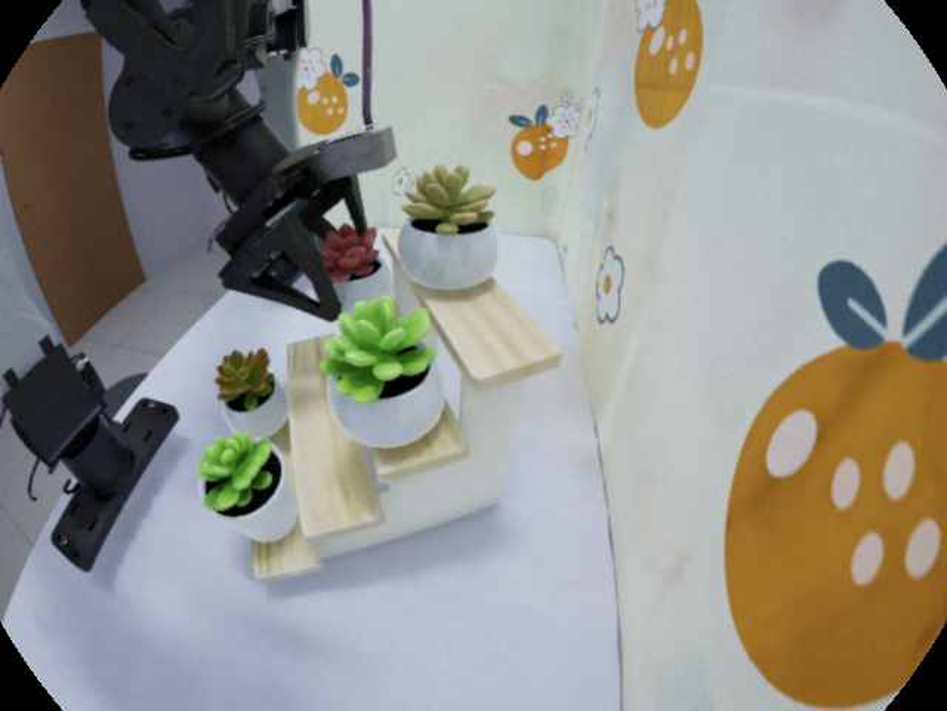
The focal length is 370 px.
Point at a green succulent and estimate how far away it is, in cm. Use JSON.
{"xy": [367, 396], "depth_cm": 16.0}
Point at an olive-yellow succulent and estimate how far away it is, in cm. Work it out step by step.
Location: (444, 256)
Edge pixels: (402, 225), (493, 225)
Apparent size = 493 − 402 = 91 px
Physical size ≈ 5.4 cm
Depth = focal length × physical size / apparent size = 370 × 5.4 / 91 = 22.0 cm
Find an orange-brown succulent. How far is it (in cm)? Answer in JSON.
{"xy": [241, 381], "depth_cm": 26.7}
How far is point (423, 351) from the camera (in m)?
0.190
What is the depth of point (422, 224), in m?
0.219
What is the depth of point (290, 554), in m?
0.217
